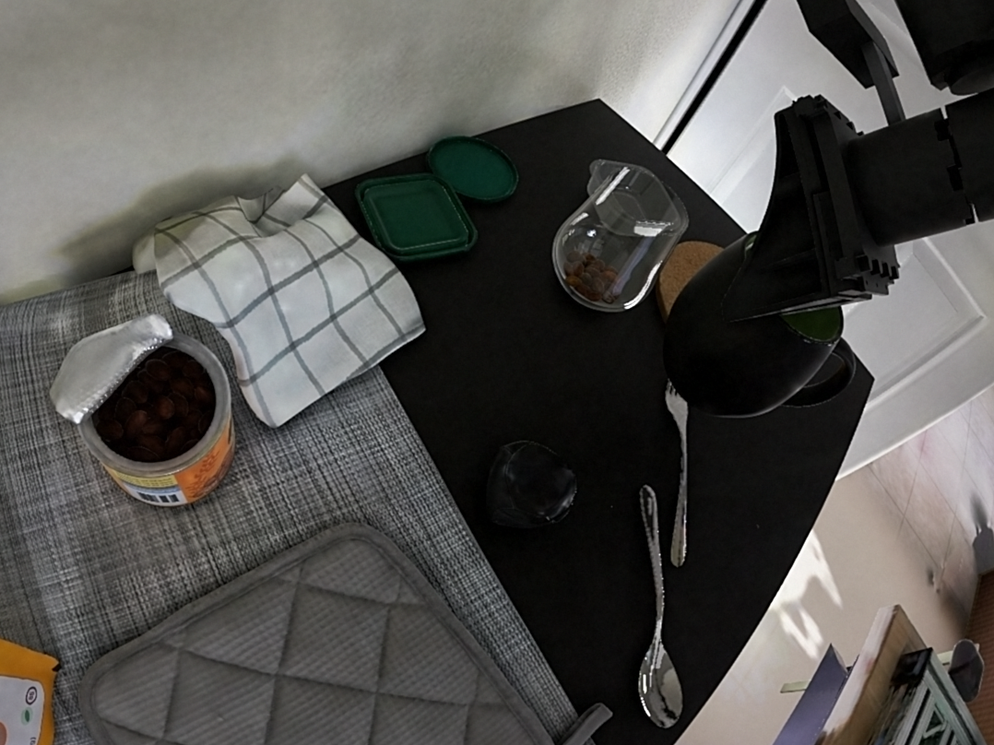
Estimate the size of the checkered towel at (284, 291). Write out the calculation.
True size: about 14.9 cm
Endpoints: (211, 204), (355, 376)
Apparent size = sqrt((355 - 211)^2 + (376 - 204)^2) = 224 px
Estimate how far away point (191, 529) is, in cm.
29.7
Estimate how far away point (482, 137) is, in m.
0.569
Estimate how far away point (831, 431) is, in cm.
45.7
